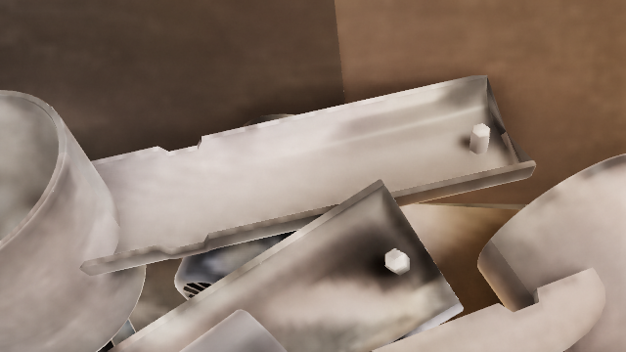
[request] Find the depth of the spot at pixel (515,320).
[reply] 12.2 cm
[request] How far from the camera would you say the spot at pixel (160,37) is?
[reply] 15.5 cm
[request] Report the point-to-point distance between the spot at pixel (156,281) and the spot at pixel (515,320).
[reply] 13.3 cm
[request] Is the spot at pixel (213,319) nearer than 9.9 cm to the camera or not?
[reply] no
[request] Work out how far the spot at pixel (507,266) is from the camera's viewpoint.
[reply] 15.4 cm
